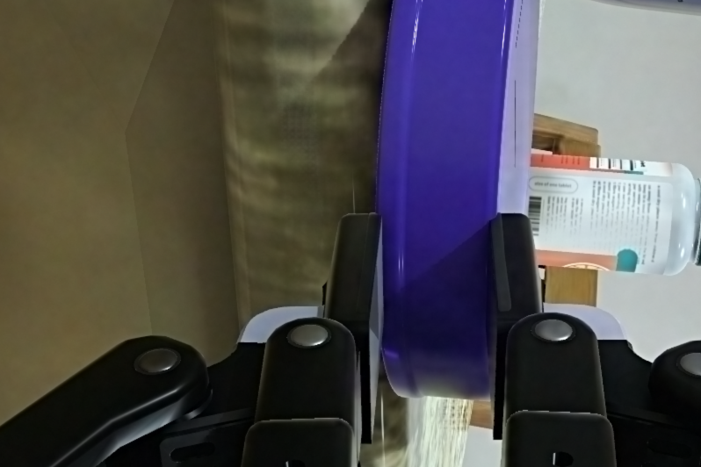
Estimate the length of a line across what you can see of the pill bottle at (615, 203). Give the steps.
True size ≈ 5.0 cm
Opposite edges: (611, 271), (619, 158)
Size in the image = √((619 − 611)² + (271 − 158)²) = 113 px
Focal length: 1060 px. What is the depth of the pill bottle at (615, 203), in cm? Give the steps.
Distance = focal length × true size / size in the image = 1060 × 5.0 / 113 = 46.9 cm
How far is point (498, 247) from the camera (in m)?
0.168
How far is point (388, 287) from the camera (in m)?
0.184
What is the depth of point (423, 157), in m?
0.176
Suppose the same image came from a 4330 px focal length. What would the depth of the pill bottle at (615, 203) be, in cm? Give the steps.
Distance = focal length × true size / size in the image = 4330 × 5.0 / 113 = 191.6 cm
